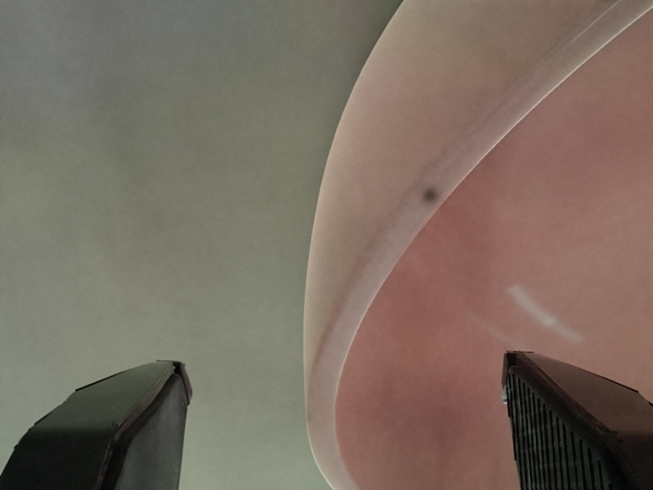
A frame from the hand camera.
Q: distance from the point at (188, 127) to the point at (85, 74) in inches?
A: 0.7
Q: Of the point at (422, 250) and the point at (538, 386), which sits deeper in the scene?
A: point at (422, 250)
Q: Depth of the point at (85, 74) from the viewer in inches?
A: 4.1
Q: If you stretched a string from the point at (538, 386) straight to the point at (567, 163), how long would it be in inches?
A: 3.0
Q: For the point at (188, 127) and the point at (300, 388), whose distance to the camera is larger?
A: point at (300, 388)
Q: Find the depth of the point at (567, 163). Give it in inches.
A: 5.4
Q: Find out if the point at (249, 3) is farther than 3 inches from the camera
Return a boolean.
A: true
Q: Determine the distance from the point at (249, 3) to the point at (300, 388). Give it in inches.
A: 4.3
